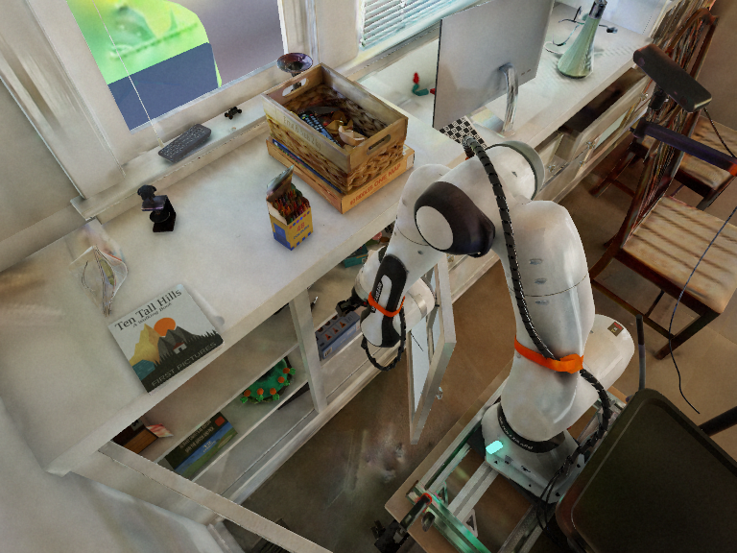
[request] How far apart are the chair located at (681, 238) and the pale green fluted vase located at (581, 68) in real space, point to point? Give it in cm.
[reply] That's roughly 81.5 cm.
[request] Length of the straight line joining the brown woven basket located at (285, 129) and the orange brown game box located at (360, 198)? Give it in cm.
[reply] approx 24.0 cm
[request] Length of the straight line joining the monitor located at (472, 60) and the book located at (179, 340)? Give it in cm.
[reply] Around 111.3 cm.
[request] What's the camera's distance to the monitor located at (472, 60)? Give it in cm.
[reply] 134.8 cm.
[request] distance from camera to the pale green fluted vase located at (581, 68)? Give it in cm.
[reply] 177.2 cm from the camera.
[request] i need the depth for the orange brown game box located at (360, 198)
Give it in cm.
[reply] Looks like 111.7 cm.
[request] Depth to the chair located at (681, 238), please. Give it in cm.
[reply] It's about 190.1 cm away.
